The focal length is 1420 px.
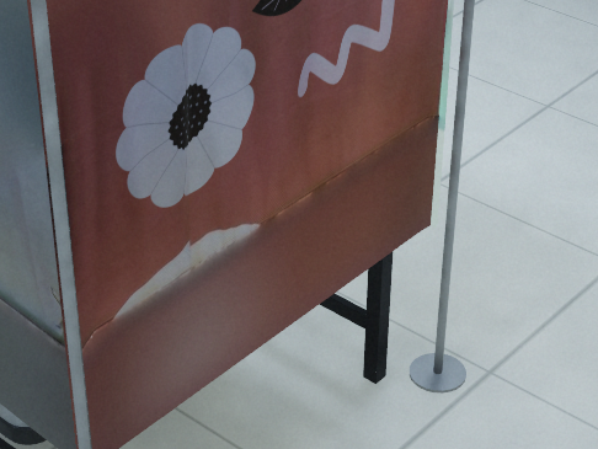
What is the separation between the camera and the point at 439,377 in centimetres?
345.0

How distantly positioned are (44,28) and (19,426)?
1381mm

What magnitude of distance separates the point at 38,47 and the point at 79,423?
2.369ft

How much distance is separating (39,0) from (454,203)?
55.79 inches

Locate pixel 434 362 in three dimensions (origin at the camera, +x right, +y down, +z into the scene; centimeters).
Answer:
(33.0, 33.5, 344.3)

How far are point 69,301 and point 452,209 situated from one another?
3.807 feet

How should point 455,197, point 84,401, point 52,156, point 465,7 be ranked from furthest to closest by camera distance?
1. point 455,197
2. point 465,7
3. point 84,401
4. point 52,156

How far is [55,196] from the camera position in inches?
84.99

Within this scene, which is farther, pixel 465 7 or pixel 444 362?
pixel 444 362

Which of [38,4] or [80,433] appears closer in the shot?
[38,4]

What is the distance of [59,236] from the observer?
7.225 ft

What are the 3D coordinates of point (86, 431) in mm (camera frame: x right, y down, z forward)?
(-364, 355, 2441)

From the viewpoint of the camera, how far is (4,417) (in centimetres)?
316.0

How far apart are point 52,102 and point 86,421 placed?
62.9 cm

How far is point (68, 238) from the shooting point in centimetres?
221.0

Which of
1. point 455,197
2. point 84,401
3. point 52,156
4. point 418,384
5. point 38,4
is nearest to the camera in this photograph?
point 38,4

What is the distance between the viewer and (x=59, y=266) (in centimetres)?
224.0

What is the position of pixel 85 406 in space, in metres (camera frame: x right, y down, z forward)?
(-0.362, 0.309, 2.411)

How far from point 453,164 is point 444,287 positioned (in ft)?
1.113

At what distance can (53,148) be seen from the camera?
210.9 centimetres

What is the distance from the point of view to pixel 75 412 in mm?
2417

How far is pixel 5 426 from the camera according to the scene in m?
3.163

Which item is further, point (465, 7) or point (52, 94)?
point (465, 7)
